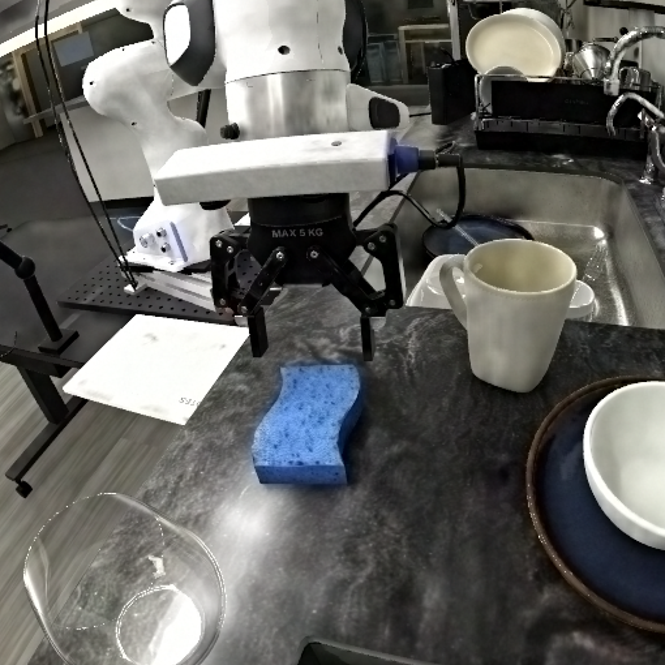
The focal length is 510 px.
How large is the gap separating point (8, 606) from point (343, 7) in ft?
5.367

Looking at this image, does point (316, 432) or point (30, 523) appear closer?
point (316, 432)

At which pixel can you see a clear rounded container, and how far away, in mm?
(120, 623), 200 mm

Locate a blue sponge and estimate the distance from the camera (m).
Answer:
[324,399], 0.416 m

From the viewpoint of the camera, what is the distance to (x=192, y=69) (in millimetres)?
345

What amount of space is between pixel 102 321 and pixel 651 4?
3.408 feet

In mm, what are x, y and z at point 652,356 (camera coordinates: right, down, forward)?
(315, 23, 433)

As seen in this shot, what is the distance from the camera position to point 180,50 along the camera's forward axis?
332 mm

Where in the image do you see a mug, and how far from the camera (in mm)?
(510,273), 441 mm

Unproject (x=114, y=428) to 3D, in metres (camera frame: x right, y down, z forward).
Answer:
(-0.804, 0.351, 1.736)

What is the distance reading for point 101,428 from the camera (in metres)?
1.743

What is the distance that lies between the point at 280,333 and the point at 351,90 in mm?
291

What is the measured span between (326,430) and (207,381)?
1.115 ft

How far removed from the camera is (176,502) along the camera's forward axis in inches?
14.75

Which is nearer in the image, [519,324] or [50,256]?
[519,324]

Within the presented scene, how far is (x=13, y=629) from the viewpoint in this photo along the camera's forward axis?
3.529 ft

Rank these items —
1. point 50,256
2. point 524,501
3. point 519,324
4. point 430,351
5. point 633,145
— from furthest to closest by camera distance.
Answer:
1. point 50,256
2. point 633,145
3. point 430,351
4. point 519,324
5. point 524,501

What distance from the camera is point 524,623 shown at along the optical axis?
260mm

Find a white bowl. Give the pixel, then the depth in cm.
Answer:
(655, 453), 32.2 cm

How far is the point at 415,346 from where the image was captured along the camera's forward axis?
19.62 inches

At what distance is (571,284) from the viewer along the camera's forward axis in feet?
1.182
